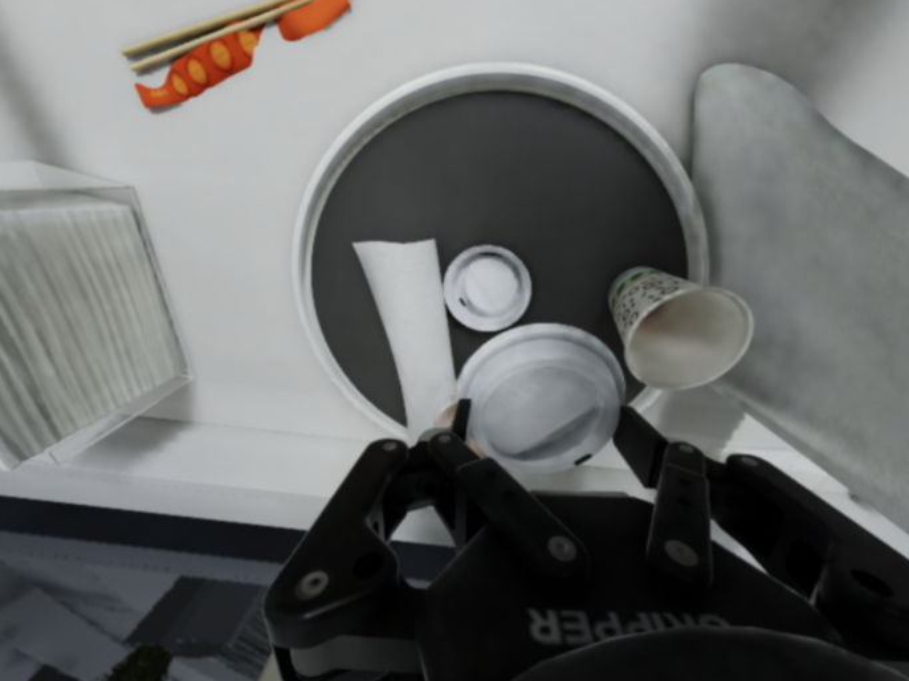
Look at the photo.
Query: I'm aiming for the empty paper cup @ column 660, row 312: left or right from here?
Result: right
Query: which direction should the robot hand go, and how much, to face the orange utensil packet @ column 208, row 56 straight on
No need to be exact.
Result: left: 11 inches, up: 10 inches
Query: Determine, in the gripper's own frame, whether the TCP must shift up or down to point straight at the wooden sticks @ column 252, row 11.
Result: up
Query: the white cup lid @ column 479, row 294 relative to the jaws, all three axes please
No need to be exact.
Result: left: 2 inches, up: 2 inches, forward: 7 inches
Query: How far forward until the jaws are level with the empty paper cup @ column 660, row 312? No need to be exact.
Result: approx. 7 inches
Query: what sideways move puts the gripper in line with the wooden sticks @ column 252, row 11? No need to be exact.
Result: left: 9 inches
